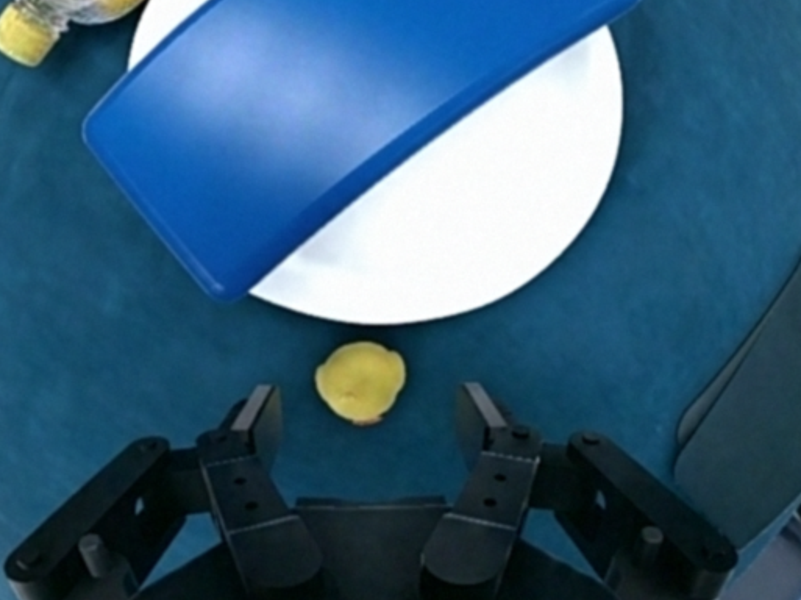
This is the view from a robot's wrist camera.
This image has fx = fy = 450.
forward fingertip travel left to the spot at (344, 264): 4 centimeters.
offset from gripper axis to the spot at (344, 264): Left: 1 centimeter / up: 5 centimeters.
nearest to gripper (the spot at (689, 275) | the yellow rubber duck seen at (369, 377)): The yellow rubber duck seen at (369, 377).
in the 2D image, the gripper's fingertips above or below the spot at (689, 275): Below.
